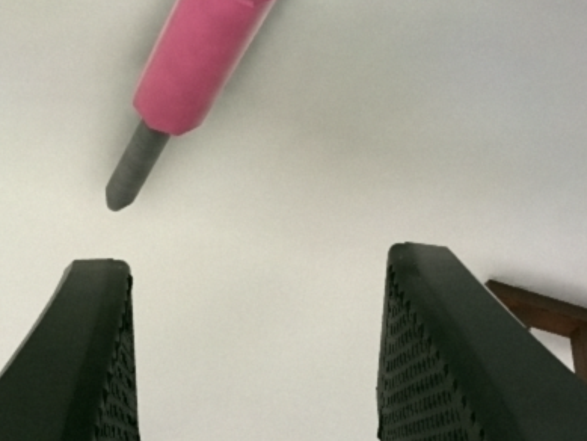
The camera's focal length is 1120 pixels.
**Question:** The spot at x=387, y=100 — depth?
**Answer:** It's about 19.3cm away.

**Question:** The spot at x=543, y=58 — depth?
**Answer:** It's about 18.4cm away.

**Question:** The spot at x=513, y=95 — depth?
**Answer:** It's about 19.1cm away.

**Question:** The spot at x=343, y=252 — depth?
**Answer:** It's about 22.8cm away.

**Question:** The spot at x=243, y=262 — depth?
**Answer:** It's about 23.2cm away.

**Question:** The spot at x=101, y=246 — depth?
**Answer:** It's about 23.0cm away.

